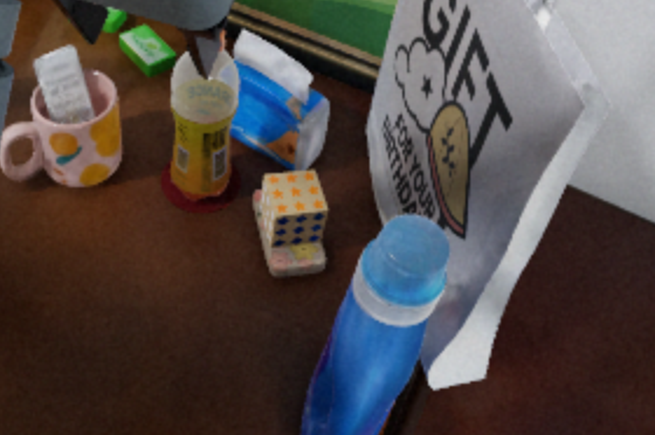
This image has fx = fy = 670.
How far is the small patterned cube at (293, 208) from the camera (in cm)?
69.8
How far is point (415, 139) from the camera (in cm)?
67.4
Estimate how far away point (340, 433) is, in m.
0.470
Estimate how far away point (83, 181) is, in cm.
67.6
